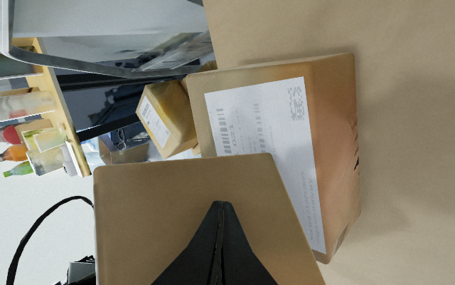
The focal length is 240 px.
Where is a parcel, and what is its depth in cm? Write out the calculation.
Position in the image: (170, 122)
Edges: (153, 83), (182, 151)
Apparent span = √((182 - 153)² + (151 - 83)²) = 74 px
True span ≈ 18.5 cm
Distance = focal length × true span / apparent span = 240 × 18.5 / 74 = 60.0 cm
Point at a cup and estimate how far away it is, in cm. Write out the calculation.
Position in the image: (43, 139)
Edges: (36, 144), (65, 132)
Apparent span = √((65 - 36)² + (144 - 132)²) = 31 px
True span ≈ 11.6 cm
Distance = focal length × true span / apparent span = 240 × 11.6 / 31 = 89.8 cm
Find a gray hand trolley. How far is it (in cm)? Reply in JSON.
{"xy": [180, 52], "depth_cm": 55.7}
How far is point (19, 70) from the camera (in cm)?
83.1
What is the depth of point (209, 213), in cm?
8.4
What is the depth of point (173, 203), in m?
0.10
